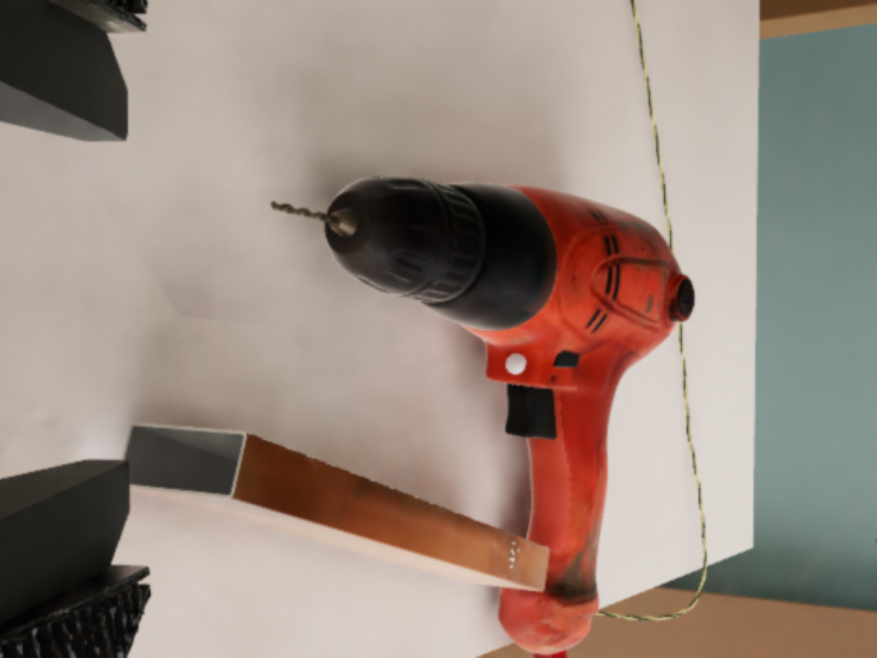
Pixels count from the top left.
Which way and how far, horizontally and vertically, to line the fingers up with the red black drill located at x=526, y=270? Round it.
5 cm right; 1 cm up
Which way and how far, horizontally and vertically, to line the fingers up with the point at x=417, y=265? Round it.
2 cm right; 1 cm up
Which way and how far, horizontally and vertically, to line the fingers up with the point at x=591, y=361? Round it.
8 cm right; 3 cm down
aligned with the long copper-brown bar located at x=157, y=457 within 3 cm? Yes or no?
no
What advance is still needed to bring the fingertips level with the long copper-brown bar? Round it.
11 cm
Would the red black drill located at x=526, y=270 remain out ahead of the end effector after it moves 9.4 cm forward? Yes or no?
yes
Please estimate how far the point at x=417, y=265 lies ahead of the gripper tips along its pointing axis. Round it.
17 cm
